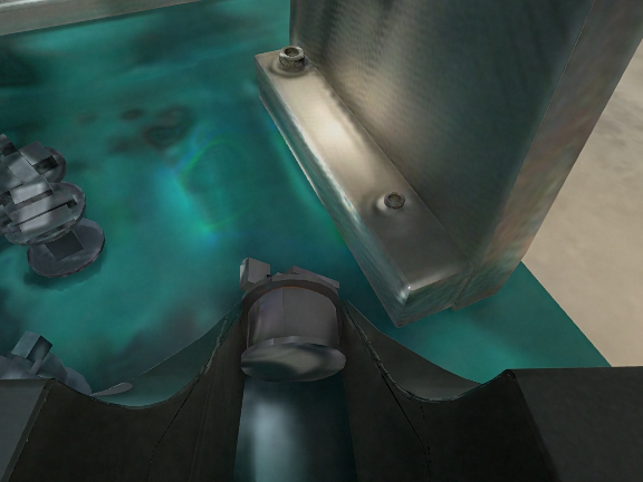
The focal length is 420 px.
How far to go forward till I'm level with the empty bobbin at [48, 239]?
approximately 20 millimetres
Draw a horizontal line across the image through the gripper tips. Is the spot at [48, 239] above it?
yes
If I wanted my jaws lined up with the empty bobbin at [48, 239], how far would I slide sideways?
left by 87 millimetres
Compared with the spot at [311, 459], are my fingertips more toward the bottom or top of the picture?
top
